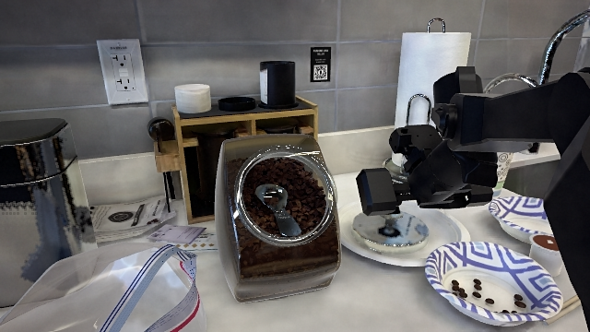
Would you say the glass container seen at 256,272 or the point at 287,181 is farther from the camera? point at 287,181
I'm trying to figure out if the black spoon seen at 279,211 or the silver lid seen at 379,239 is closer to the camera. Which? black spoon
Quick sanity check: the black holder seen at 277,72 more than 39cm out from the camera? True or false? true
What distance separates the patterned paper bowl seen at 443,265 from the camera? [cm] 50.7
